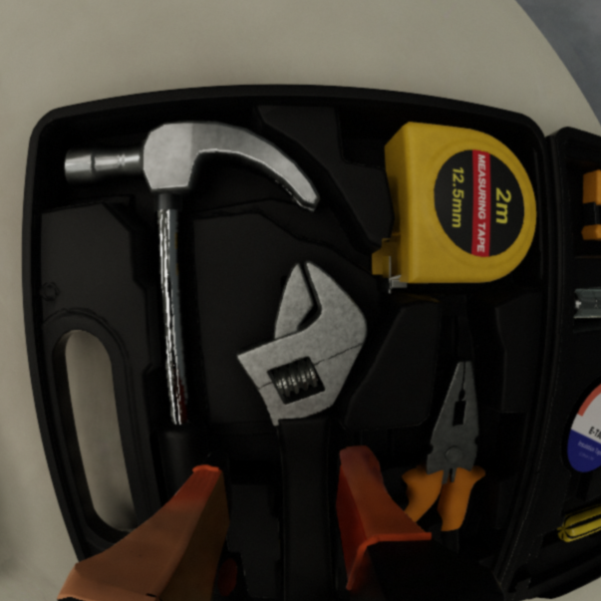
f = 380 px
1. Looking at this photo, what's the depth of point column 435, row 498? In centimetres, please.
Somewhere near 13.9 centimetres.
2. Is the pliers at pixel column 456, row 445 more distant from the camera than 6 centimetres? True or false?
true
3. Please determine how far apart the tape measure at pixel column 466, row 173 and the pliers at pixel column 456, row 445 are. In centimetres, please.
~10.6 centimetres
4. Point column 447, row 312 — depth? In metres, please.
0.146 metres.
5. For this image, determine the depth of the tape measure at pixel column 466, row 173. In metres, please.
The camera is 0.114 metres from the tape measure at pixel column 466, row 173.
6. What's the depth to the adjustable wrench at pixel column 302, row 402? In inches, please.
Its depth is about 5.1 inches.
